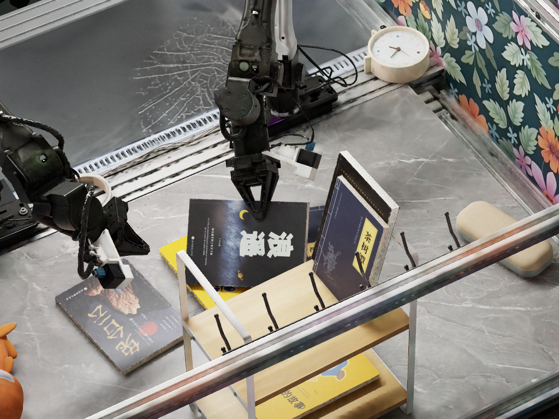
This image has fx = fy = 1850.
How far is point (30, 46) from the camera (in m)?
3.631
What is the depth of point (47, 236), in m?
3.265
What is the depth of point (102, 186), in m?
3.324
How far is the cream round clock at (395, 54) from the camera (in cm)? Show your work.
Physical size ~ 11.4 cm
Endpoints: (367, 54), (428, 54)
Size in the image = 428 - 367 = 61 px
Distance from the camera = focal length * physical size / size in the image = 1850 * 11.4 / 61 = 345.7 cm
